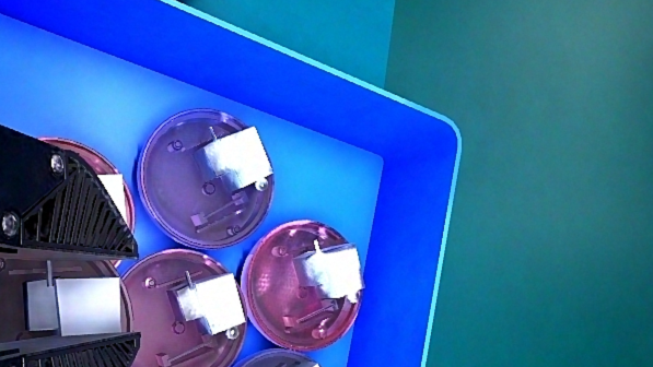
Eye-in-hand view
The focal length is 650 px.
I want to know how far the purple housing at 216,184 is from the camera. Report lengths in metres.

0.307 m, roughly.

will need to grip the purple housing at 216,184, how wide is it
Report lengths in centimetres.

Close to 6.1 cm.

